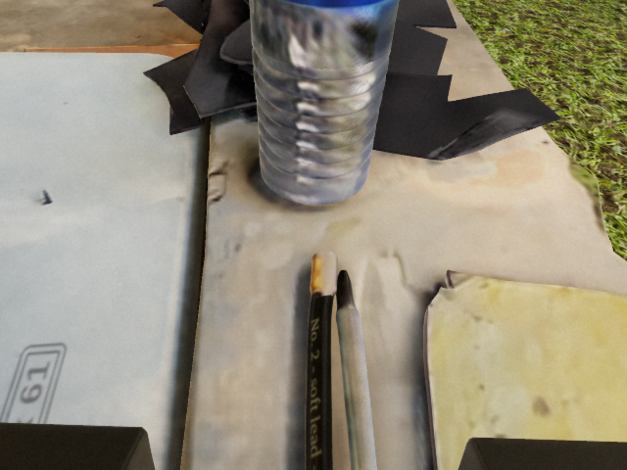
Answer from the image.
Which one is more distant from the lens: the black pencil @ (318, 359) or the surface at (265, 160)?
the surface at (265, 160)
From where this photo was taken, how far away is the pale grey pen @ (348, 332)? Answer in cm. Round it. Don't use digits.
twenty centimetres
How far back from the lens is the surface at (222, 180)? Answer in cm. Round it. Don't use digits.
twenty-seven centimetres
